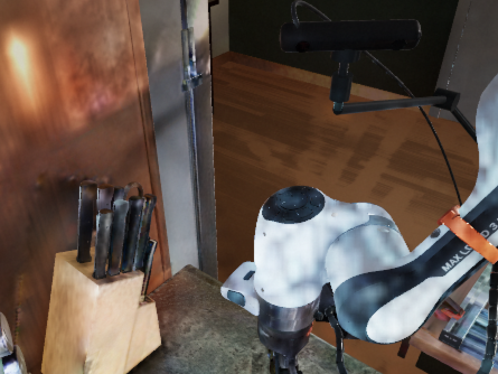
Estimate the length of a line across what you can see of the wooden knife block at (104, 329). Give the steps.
Physical span ≈ 18.7 cm
Edge pixels: (47, 322), (159, 336)
Apparent span = √((159 - 47)² + (336 - 322)²) = 113 px
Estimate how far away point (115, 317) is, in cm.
74.0
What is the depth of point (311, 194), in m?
0.558
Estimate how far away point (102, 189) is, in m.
0.675
